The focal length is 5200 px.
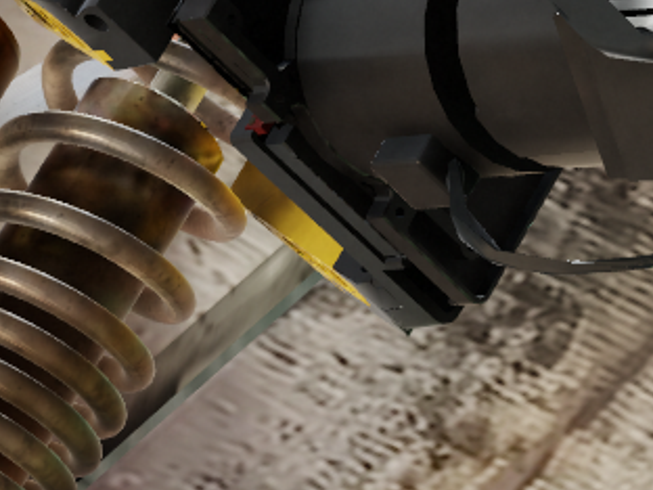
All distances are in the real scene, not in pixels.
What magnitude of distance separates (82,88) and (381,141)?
0.771 feet

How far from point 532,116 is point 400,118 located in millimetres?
41

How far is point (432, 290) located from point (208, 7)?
0.096 m

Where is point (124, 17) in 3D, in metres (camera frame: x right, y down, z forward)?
(-0.044, -0.049, 1.126)

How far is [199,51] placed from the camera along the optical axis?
3.674ft

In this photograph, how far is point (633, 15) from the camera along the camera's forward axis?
39.23 inches

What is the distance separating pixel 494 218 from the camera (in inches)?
45.52

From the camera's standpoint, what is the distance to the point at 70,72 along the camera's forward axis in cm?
120.3

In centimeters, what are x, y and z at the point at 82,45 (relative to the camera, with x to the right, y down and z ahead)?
(-5.4, -4.4, 115.6)

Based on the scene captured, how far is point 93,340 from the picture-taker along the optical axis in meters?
1.165

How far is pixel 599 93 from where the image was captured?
39.57 inches

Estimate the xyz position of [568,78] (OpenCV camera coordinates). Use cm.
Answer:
(4.9, -3.4, 105.1)

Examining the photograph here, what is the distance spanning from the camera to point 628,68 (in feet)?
3.257

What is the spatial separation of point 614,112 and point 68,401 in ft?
0.704

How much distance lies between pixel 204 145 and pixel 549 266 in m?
0.143

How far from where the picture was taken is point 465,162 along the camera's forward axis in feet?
3.609

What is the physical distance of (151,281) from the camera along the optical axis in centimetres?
117.1
